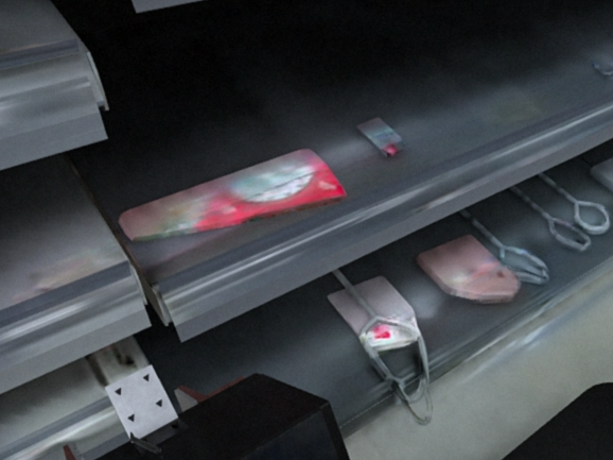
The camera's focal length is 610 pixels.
The 3D distance between the whitish packet at x=612, y=172 and the red packet at x=191, y=210 comes to 47 inches.
When the red packet at x=191, y=210 and the whitish packet at x=612, y=172 are compared by distance to the camera, the closer is the red packet.
From where the picture was taken, pixel x=410, y=260 is about 49 inches away.
Of pixel x=310, y=133 and pixel x=475, y=308, the more remote from the camera is pixel x=475, y=308.
Comparing pixel x=371, y=339 and pixel x=506, y=220, the smaller distance from the camera belongs to pixel x=371, y=339.
From the lens, pixel x=176, y=272 is about 24 inches away.
